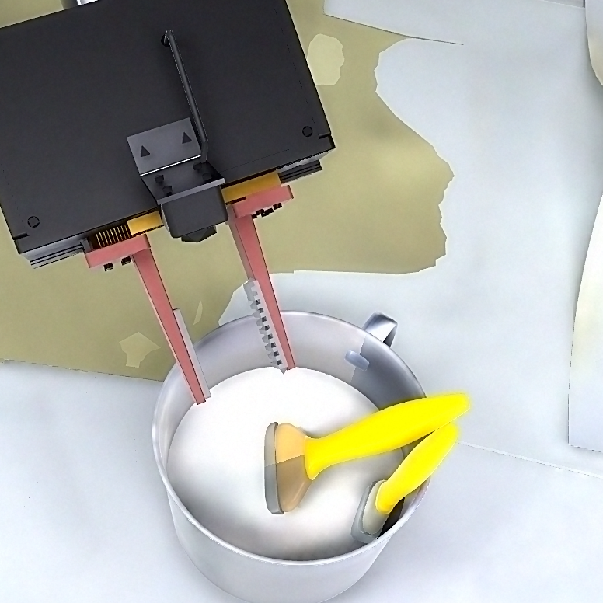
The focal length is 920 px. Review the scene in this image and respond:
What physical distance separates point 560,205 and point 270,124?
1.172 feet

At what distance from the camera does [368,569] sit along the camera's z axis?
50.8 cm

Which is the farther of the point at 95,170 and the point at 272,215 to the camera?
the point at 272,215

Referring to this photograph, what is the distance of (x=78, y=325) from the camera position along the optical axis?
57.7 cm

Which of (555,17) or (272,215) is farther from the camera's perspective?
(555,17)

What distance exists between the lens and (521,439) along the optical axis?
563mm

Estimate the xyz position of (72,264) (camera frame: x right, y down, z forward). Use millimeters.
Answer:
(-150, -24, 604)

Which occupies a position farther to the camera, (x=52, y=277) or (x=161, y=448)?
(x=52, y=277)

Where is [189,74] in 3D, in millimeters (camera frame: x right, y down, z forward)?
(-46, -94, 383)

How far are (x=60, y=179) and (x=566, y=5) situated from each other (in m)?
0.606

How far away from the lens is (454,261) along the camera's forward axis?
0.641 m

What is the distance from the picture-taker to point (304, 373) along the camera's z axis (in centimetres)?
52.5

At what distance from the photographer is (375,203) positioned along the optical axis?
0.662 metres

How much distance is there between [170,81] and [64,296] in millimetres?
245

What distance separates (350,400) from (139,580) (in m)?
0.150

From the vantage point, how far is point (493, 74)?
762 mm

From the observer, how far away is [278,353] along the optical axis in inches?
15.83

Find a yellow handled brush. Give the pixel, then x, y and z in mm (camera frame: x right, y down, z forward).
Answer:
[284, 452], at (-9, 80, 487)
